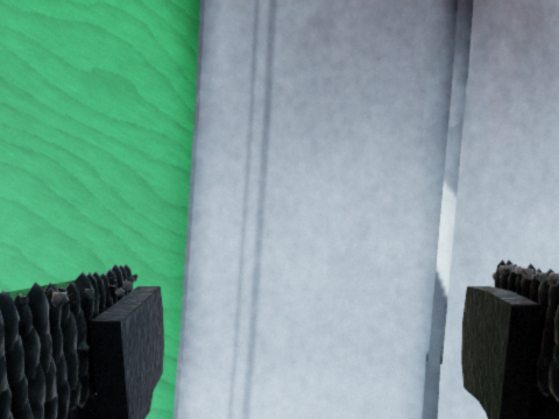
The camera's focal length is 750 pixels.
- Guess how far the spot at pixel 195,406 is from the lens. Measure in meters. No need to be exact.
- I'd estimate 0.20m.
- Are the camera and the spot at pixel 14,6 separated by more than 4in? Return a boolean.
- true
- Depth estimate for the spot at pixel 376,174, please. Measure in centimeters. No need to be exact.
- Its depth is about 20cm.
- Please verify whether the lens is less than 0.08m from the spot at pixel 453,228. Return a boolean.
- false
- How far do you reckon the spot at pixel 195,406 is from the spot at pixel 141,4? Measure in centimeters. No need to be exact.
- Somewhere around 11cm.
